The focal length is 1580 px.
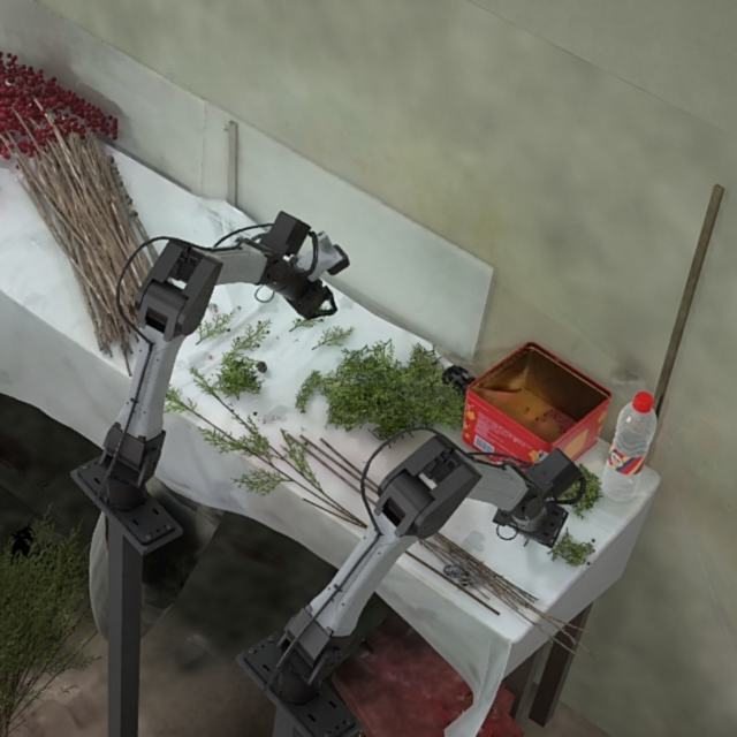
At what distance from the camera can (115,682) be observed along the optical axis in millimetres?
2956

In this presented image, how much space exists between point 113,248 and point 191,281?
654 millimetres

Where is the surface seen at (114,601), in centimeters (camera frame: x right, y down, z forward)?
(-44.9, 41.3, 279.2)

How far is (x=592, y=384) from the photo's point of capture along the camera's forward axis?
2.807 m

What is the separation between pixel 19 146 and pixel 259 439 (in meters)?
0.897

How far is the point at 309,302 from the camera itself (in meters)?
2.757

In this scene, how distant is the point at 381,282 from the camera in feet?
9.942

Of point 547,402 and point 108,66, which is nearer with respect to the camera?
point 547,402

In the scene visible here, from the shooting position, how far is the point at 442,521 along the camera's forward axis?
224.4 centimetres

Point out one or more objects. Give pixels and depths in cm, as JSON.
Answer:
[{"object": "berry stem", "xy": [21, 115], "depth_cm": 323.2}, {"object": "branch", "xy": [250, 440], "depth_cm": 273.5}, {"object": "red open tin box", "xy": [519, 381], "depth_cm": 290.8}, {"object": "clear plastic water bottle", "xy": [615, 469], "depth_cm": 271.5}]

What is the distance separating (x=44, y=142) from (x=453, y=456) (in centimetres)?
137.2

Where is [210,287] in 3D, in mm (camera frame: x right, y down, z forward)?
(-244, -125, 2426)

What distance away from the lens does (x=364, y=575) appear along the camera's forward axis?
2259mm

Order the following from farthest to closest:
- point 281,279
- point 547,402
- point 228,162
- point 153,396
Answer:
point 228,162 → point 547,402 → point 281,279 → point 153,396

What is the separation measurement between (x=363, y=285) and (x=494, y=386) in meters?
0.384

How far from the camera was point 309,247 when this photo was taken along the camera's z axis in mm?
3112

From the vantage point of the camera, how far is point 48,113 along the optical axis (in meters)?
3.275

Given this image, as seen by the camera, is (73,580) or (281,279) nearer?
(281,279)
